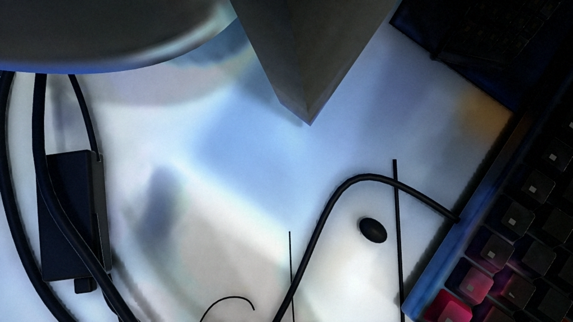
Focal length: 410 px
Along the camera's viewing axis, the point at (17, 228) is 9.4 inches out.
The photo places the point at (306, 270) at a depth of 9.3 inches.
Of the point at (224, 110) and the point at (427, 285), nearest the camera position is the point at (427, 285).
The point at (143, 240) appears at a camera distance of 9.5 inches.
